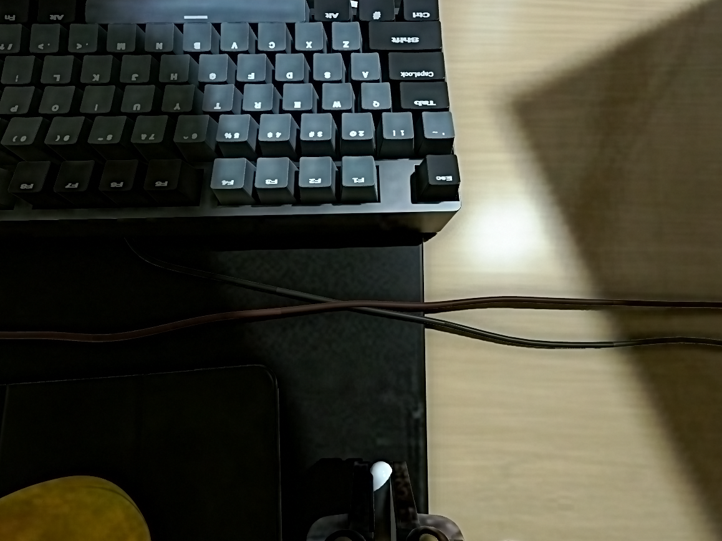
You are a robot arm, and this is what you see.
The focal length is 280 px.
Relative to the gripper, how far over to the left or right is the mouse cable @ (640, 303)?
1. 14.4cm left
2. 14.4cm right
2
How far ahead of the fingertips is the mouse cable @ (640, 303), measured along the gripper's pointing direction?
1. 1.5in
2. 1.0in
1
